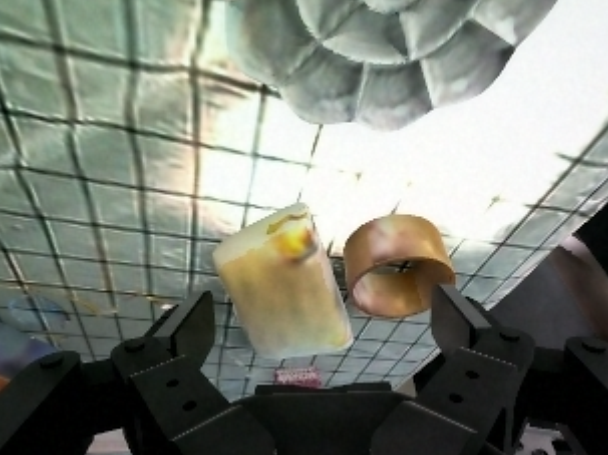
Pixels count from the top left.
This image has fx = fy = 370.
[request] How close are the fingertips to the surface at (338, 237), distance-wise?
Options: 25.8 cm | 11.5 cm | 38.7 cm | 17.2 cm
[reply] 17.2 cm
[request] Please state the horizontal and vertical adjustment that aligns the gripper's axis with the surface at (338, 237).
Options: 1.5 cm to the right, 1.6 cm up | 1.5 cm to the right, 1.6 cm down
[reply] 1.5 cm to the right, 1.6 cm down
